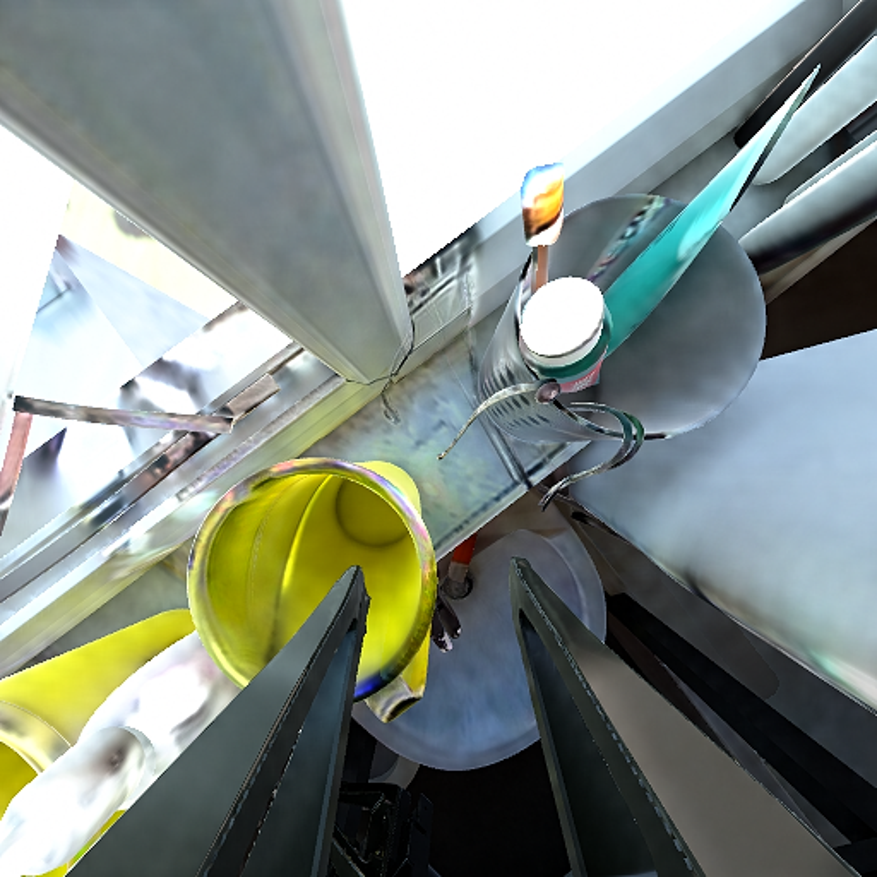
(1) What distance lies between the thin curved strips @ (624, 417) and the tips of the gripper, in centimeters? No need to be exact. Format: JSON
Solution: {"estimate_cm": 10}
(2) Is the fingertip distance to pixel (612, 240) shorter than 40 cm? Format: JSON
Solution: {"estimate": true}
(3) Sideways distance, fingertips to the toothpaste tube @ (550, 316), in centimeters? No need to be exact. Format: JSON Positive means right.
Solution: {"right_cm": 4}
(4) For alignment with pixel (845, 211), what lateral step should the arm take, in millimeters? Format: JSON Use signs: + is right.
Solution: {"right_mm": 294}
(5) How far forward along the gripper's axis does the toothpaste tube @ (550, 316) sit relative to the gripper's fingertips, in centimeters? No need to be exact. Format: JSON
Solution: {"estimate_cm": 4}
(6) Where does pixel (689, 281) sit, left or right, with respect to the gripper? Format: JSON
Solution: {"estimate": "right"}
